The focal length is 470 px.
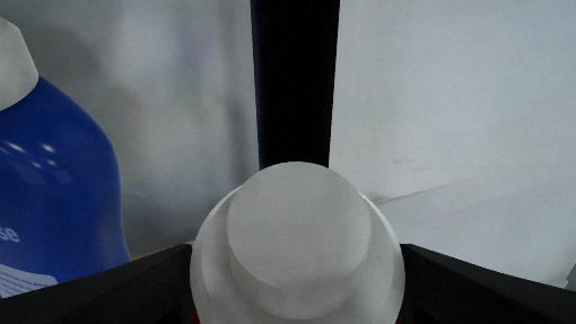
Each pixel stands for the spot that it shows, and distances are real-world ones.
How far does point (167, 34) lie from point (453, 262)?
290 millimetres

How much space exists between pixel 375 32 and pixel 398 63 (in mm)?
43

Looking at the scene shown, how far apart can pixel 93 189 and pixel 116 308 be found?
0.436ft

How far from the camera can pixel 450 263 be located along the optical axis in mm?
78

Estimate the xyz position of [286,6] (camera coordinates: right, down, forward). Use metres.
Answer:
(-0.001, -0.098, 0.296)

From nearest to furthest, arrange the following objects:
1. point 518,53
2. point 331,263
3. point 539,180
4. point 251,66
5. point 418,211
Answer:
point 331,263 → point 251,66 → point 518,53 → point 418,211 → point 539,180

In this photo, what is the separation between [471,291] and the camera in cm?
6.6

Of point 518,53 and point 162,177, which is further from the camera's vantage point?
point 518,53

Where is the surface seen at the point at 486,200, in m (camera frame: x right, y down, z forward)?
(0.254, 0.049, 0.603)

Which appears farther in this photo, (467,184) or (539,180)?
(539,180)

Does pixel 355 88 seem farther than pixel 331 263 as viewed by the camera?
Yes

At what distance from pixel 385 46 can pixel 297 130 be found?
11.1 cm

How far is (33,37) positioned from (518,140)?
50.1 cm

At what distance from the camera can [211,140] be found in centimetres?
39.4

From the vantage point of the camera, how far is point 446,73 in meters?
0.443

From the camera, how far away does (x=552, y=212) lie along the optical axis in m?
0.689

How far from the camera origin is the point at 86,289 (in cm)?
6.1

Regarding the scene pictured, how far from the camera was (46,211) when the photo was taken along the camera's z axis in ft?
0.583

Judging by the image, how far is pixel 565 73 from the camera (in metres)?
0.504

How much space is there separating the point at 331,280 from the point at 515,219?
2.184 feet

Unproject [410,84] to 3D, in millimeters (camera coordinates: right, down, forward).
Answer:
(113, -72, 434)

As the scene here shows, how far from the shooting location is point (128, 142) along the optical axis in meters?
0.367

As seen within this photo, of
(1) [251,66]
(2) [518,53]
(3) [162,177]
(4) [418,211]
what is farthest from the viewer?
(4) [418,211]
